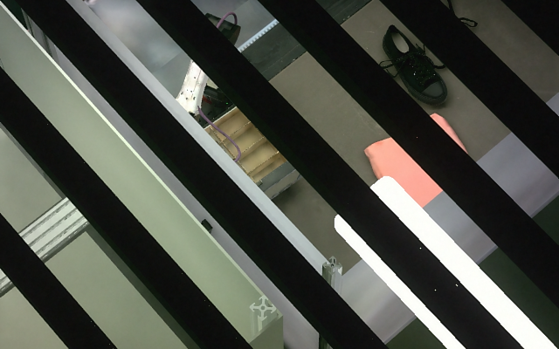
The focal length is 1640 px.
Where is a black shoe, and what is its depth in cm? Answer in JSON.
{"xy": [426, 78], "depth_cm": 447.0}
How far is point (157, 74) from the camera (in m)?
4.529
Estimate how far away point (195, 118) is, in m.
4.140
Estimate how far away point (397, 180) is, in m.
4.398
